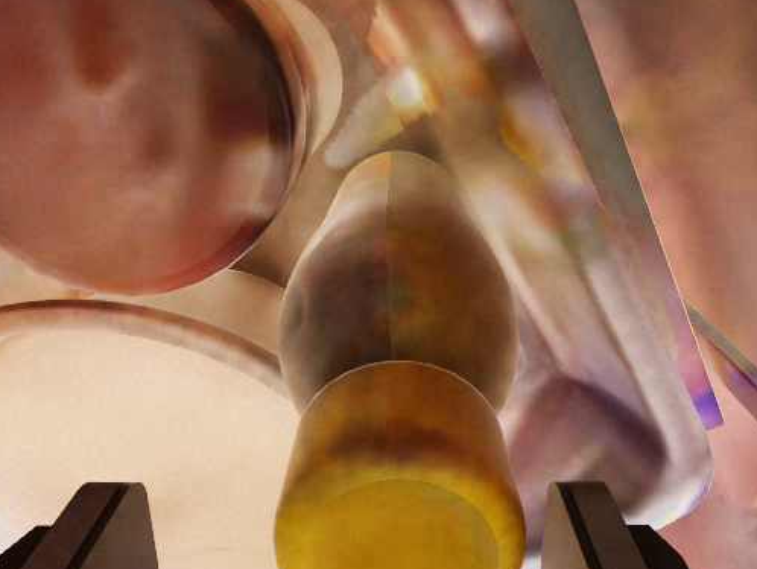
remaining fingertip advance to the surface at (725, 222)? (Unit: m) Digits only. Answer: 0.116
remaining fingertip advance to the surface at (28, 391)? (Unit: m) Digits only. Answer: 0.090
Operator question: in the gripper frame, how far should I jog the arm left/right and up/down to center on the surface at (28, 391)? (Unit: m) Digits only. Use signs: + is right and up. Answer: (-0.105, -0.035)
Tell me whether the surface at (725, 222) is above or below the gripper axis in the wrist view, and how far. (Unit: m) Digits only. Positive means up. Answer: +0.011
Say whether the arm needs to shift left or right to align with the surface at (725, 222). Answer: right
